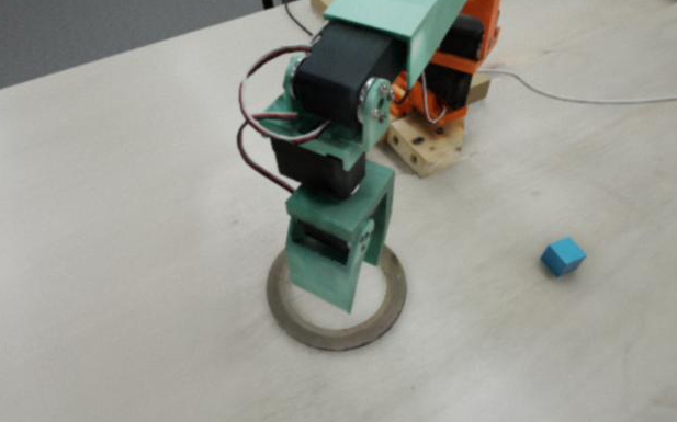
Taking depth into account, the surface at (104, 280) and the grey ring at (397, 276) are twenty-three centimetres apart.
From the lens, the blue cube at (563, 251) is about thirty-two centimetres away.
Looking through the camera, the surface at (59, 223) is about thirty-seven centimetres away.
